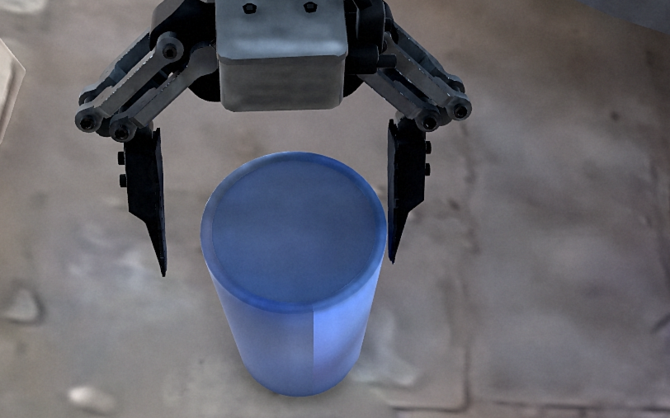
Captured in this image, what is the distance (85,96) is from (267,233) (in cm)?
9.1

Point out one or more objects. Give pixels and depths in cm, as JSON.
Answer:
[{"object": "blue tumbler", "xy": [304, 220], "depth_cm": 55.4}]

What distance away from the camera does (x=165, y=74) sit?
1.744 ft

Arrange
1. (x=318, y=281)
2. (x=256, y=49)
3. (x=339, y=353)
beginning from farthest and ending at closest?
(x=339, y=353), (x=318, y=281), (x=256, y=49)

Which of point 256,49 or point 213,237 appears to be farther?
point 213,237

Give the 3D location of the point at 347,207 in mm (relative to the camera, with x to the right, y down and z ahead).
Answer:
(5, -1, 558)

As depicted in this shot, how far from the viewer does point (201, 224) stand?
0.552 m

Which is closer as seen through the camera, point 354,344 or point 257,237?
point 257,237

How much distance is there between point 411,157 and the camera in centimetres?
53.4

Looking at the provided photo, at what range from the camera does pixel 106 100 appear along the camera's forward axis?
504 mm

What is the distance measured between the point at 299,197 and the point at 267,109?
0.367ft

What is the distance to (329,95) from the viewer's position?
0.448m

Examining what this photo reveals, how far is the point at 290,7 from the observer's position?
44.4 centimetres

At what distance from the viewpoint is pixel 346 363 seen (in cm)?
61.2

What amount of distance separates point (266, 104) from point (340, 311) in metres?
0.124

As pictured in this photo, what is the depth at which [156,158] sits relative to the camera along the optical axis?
0.526 meters

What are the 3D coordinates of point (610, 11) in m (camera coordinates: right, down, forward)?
(0.134, -0.096, 0.651)

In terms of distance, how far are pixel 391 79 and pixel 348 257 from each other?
0.074 metres
